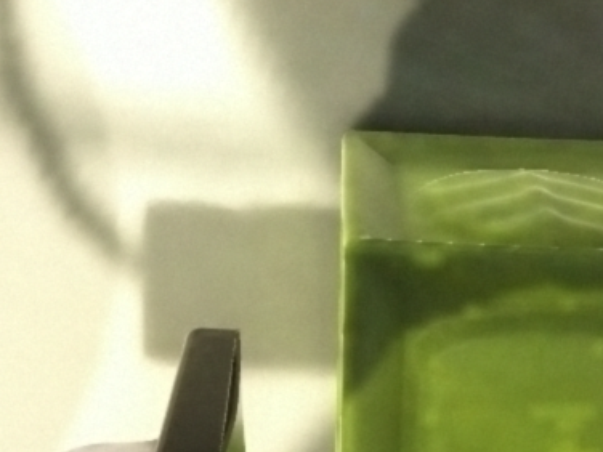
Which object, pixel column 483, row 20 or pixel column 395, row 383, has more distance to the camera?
pixel column 483, row 20
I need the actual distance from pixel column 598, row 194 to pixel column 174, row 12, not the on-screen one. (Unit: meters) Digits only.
0.071
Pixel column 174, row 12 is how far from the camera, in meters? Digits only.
0.189
